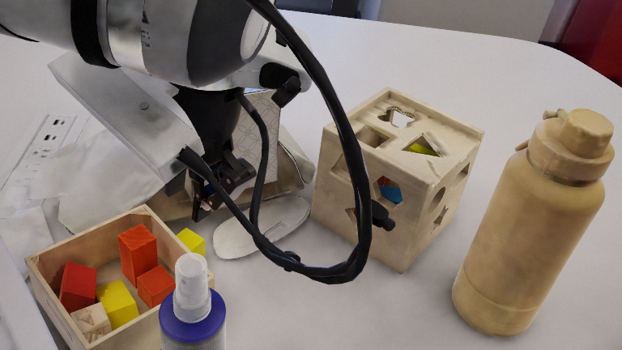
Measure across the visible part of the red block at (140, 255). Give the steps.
True span ≈ 3.9 cm
Edges: (120, 258), (157, 253)
Apparent span = √((157 − 120)² + (258 − 253)²) = 37 px
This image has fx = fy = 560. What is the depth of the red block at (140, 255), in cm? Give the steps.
Depth = focal length × true span / apparent span = 560 × 3.9 / 37 = 59.0 cm
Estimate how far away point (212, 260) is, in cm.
64.4
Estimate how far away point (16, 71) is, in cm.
90.6
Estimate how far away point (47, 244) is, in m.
0.630
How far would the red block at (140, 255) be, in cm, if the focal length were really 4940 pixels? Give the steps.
Depth = focal length × true span / apparent span = 4940 × 3.9 / 37 = 520.7 cm
